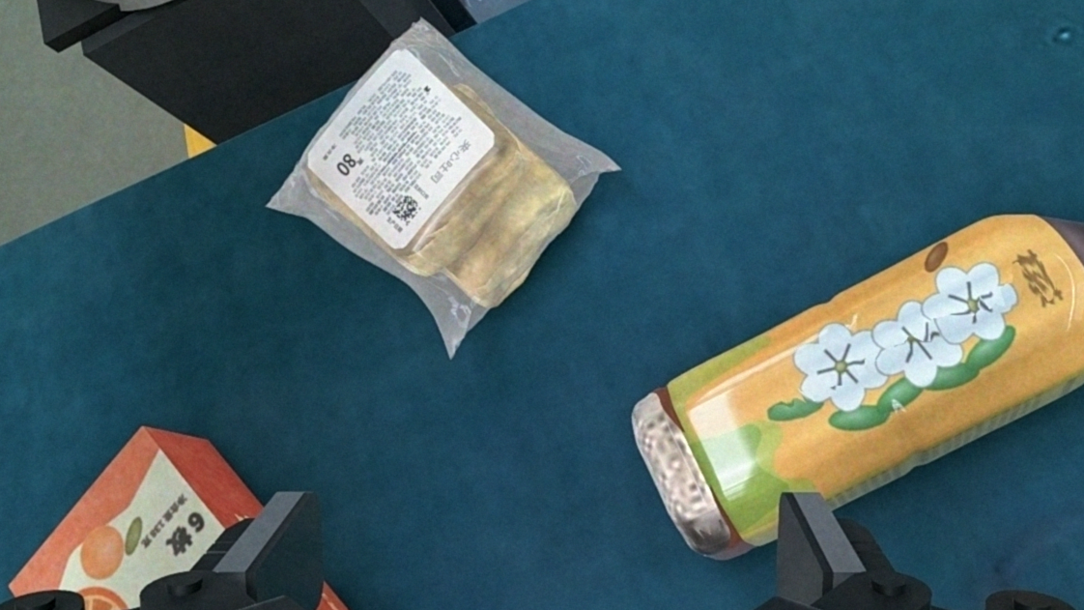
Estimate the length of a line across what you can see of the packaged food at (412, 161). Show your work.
Physical size ~ 10.9 cm
Opposite edges: (341, 102), (535, 262)
Size in pixels = sqrt((535 - 341)**2 + (262 - 102)**2) = 251 px
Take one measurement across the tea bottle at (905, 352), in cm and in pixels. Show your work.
Physical size ~ 6.4 cm
Opposite edges: (868, 278), (953, 449)
Size in pixels = sqrt((953 - 868)**2 + (449 - 278)**2) = 191 px
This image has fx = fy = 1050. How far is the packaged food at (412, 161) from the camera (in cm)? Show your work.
Distance = focal length * physical size / size in pixels = 1050 * 10.9 / 251 = 45.6 cm
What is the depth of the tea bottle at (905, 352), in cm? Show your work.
Distance = focal length * physical size / size in pixels = 1050 * 6.4 / 191 = 35.2 cm
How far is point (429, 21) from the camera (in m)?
0.758
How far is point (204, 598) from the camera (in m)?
0.147
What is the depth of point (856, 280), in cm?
41.3
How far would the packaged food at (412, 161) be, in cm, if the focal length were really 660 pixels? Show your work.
Distance = focal length * physical size / size in pixels = 660 * 10.9 / 251 = 28.7 cm
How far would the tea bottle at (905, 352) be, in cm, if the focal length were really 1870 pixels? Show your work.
Distance = focal length * physical size / size in pixels = 1870 * 6.4 / 191 = 62.7 cm
